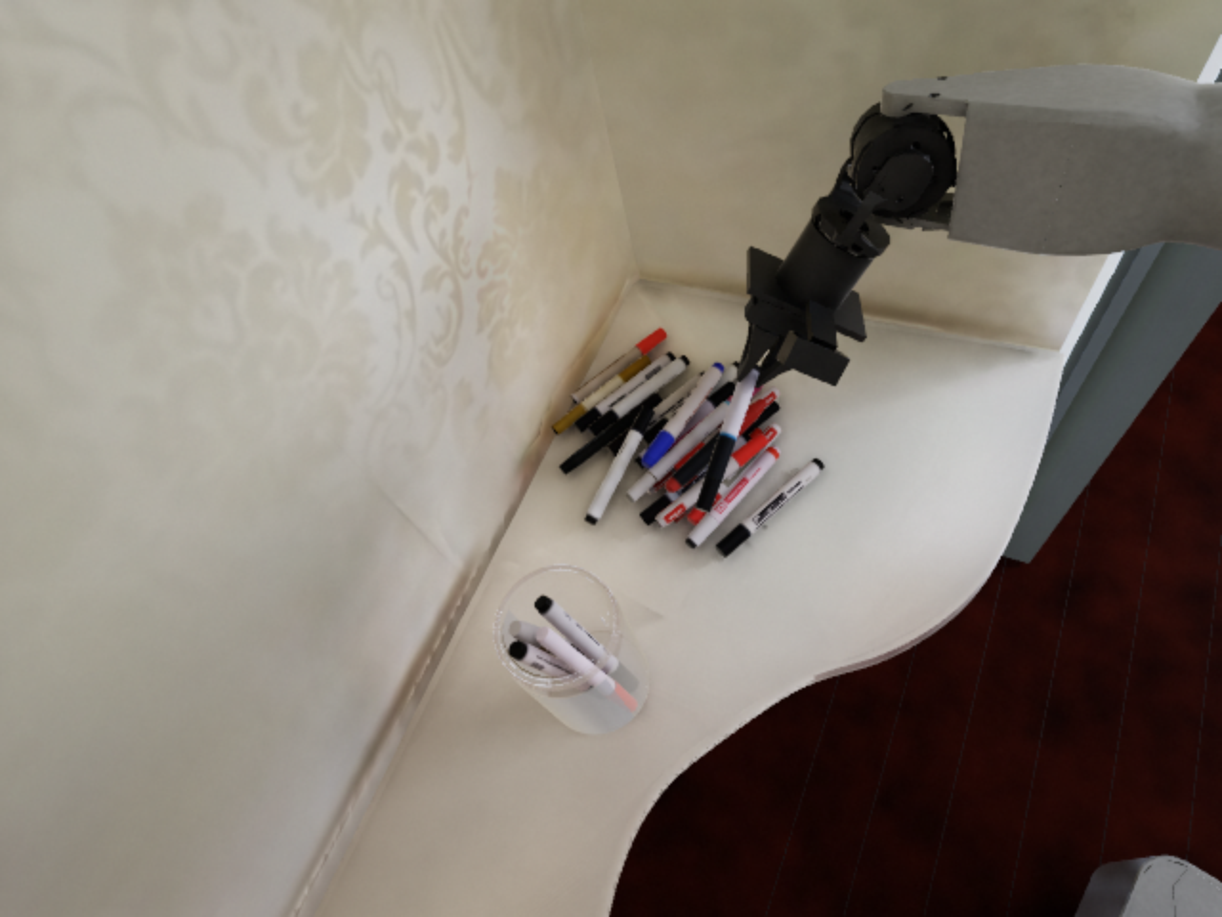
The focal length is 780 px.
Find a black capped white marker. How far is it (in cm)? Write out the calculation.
Location: (604, 499)
Edges: (588, 523), (637, 431)
Span in the image = sqrt((637 - 588)**2 + (523 - 431)**2) = 104 px
Real span ~ 11.0 cm
Distance from the camera = focal length * real span / span in the image = 780 * 11.0 / 104 = 82.5 cm
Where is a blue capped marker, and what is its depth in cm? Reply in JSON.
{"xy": [680, 423], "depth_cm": 81.2}
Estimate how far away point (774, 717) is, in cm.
151.1
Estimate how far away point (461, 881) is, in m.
0.661
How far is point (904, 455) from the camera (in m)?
0.781
